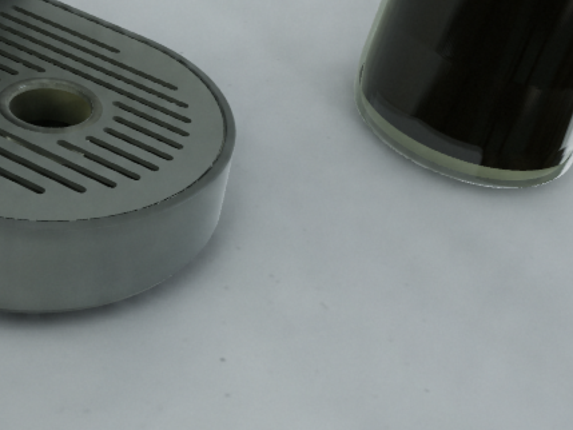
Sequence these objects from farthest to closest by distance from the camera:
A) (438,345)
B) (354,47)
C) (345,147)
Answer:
(354,47) > (345,147) > (438,345)

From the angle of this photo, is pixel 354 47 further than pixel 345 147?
Yes

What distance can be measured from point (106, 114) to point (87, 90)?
1.2 cm

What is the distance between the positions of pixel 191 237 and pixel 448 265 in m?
0.085

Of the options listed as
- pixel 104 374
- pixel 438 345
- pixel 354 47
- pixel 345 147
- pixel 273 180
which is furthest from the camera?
pixel 354 47

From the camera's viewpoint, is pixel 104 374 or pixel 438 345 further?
pixel 438 345

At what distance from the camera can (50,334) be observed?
202mm

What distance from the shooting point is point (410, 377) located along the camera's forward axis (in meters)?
0.216

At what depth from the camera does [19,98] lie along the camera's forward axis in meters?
0.228

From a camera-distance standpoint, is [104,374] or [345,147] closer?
[104,374]

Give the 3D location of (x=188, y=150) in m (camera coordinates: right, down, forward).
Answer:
(-0.027, -0.018, 0.221)

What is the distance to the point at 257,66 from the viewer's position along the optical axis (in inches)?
12.90

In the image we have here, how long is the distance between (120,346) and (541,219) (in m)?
0.157

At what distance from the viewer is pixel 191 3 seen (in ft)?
1.179

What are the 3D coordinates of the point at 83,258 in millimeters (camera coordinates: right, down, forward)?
(-48, 10, 193)

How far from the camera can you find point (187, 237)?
0.215 metres

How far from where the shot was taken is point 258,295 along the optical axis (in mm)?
227

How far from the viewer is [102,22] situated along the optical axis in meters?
0.265

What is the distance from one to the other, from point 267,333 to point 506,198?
0.118 meters

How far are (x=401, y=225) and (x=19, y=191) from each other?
0.410 ft

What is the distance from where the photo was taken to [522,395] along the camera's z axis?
8.65 inches

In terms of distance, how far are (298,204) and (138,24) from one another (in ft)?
0.402

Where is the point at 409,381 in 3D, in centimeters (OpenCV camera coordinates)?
(3.2, 4.3, 21.5)
